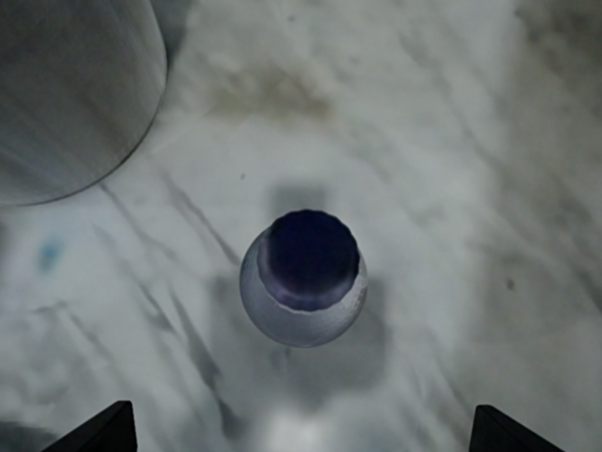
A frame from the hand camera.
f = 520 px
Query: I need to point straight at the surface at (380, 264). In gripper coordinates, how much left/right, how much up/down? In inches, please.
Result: right by 2.5 in and down by 3.4 in
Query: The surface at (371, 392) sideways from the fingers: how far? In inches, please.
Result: right by 2.1 in
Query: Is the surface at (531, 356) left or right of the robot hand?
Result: right
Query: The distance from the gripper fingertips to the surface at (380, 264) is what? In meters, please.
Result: 0.284 m
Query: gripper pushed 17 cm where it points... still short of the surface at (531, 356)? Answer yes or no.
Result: yes
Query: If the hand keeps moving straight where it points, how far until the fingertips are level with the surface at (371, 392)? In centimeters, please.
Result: 21.3 cm
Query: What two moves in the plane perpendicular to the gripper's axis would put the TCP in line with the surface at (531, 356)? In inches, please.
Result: right by 6.7 in and down by 5.6 in
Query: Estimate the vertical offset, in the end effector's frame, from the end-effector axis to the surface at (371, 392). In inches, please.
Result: down by 6.4 in
